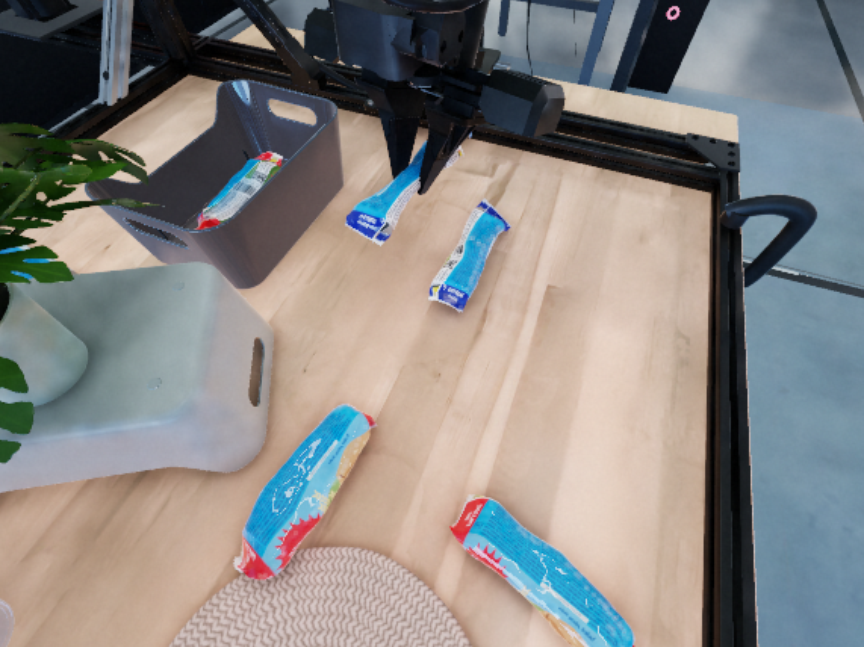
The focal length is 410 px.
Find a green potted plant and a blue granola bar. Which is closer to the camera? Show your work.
Green potted plant: at (27, 368), depth ≈ 20.2 cm
Blue granola bar: at (484, 519), depth ≈ 25.7 cm
Comparison: 20.2 < 25.7
Answer: green potted plant
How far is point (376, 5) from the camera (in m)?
0.21
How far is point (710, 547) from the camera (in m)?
0.26
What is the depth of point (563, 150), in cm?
48.6
